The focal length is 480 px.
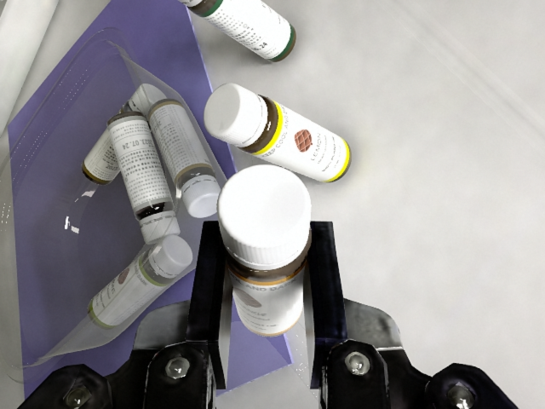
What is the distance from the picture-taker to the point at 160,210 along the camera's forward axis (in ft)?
0.909

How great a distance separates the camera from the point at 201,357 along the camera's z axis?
3.73 inches

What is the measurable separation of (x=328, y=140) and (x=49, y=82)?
0.340 metres

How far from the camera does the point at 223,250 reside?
11.8cm

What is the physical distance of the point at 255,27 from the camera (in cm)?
24.3

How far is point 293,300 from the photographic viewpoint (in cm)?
13.9

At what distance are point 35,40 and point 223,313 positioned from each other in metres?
0.468

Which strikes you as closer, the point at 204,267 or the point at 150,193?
the point at 204,267

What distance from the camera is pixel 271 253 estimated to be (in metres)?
0.105

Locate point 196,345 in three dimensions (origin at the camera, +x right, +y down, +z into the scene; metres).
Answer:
(-0.016, 0.030, 0.101)

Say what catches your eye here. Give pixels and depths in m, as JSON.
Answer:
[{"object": "white bottle", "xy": [253, 22], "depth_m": 0.240}]

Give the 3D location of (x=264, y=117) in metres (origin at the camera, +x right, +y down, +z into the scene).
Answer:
(-0.003, -0.033, 0.180)

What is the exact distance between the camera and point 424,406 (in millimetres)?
93

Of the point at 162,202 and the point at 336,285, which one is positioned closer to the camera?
the point at 336,285

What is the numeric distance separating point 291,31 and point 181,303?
0.633 ft

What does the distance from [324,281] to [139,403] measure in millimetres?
47

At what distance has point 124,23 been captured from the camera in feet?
1.250

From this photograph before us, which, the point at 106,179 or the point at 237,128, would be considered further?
the point at 106,179
